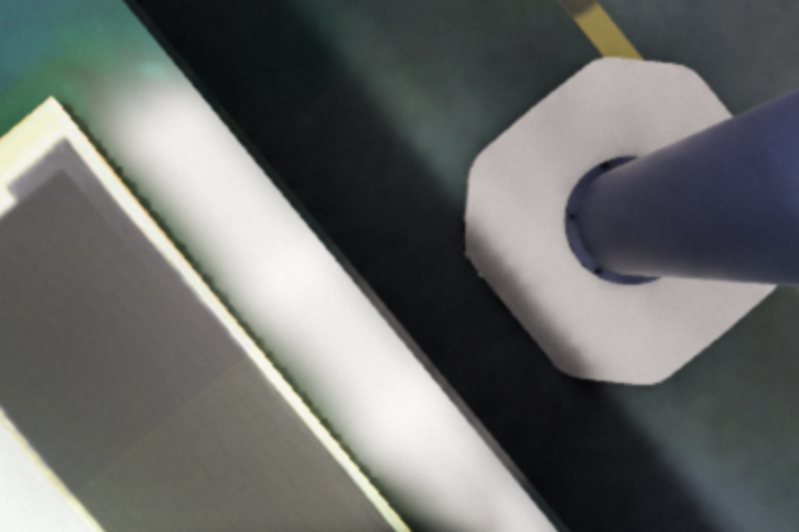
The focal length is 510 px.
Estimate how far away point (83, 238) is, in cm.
13.7
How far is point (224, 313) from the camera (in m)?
0.137
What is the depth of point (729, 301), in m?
0.858
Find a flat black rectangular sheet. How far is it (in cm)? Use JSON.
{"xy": [169, 495], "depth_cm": 13.7}
